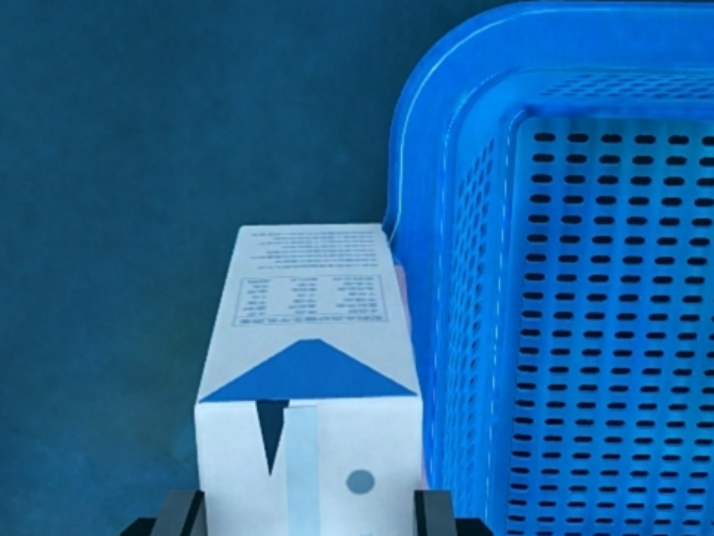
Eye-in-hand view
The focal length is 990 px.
<question>i need the depth for pixel x=610, y=394
(A) 28.4 inches
(B) 15.0 inches</question>
<answer>(B)</answer>
<question>Give the depth of pixel x=23, y=58 relative to the camera.
(A) 14.1 inches
(B) 25.3 inches
(C) 82.2 inches
(D) 45.6 inches</question>
<answer>(A)</answer>
<question>How far from pixel x=58, y=269 is pixel x=0, y=72?
(A) 1.6 inches
(B) 10.5 inches
(C) 3.0 inches
(D) 5.6 inches</question>
<answer>(C)</answer>
<question>How far from the camera would you say pixel x=58, y=269 is?
(A) 6.9 inches
(B) 1.5 inches
(C) 15.0 inches
(D) 3.2 inches</question>
<answer>(C)</answer>
<question>Give the depth of pixel x=296, y=217 relative to the camera.
(A) 8.0 inches
(B) 49.1 inches
(C) 26.8 inches
(D) 14.6 inches</question>
<answer>(D)</answer>
<question>Is the camera more than 20 inches away from pixel x=383, y=33?
(A) No
(B) Yes</question>
<answer>(A)</answer>
<question>What's the range from the camera to pixel x=178, y=121?
(A) 14.2 inches
(B) 8.6 inches</question>
<answer>(A)</answer>
